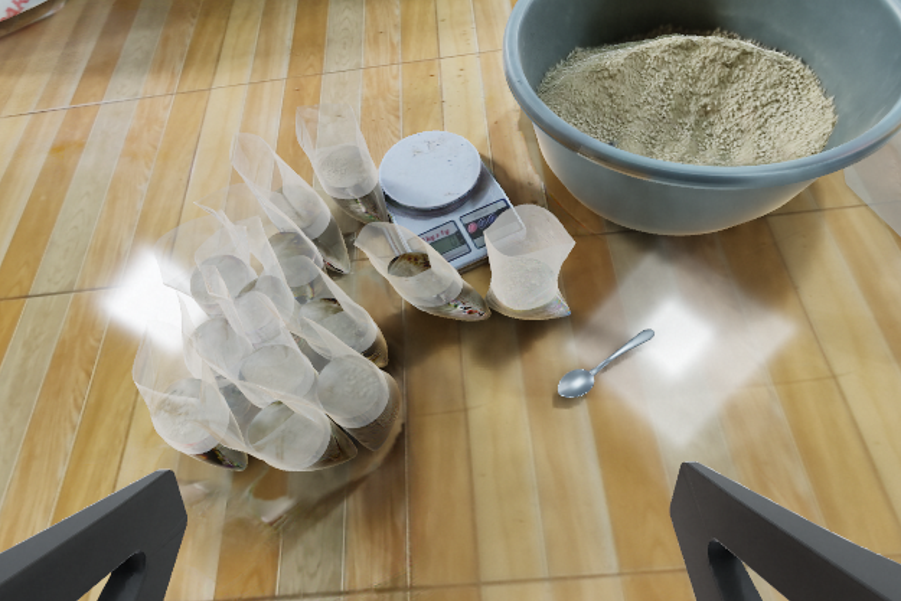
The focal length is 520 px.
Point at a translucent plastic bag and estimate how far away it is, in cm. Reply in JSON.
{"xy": [521, 239], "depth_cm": 54.3}
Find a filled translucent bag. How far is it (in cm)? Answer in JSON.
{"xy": [317, 447], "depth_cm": 47.3}
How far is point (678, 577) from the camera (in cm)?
48.2
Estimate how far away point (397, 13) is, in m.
0.94
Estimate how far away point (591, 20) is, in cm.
72.3
